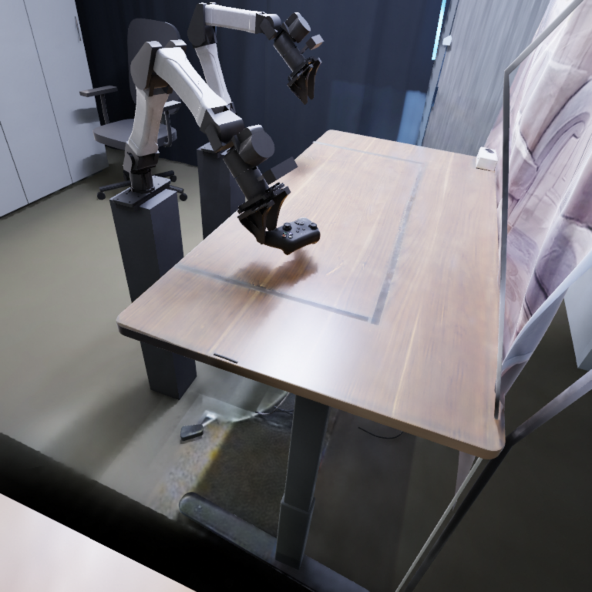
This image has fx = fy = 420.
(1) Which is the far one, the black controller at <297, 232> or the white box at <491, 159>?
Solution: The white box.
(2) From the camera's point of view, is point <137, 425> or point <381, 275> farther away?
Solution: Point <137, 425>.
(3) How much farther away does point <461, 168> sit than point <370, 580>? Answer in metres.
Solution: 0.39 m.
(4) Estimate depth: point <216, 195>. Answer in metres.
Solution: 1.70 m.
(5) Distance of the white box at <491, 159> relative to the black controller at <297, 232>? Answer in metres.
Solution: 1.07 m.
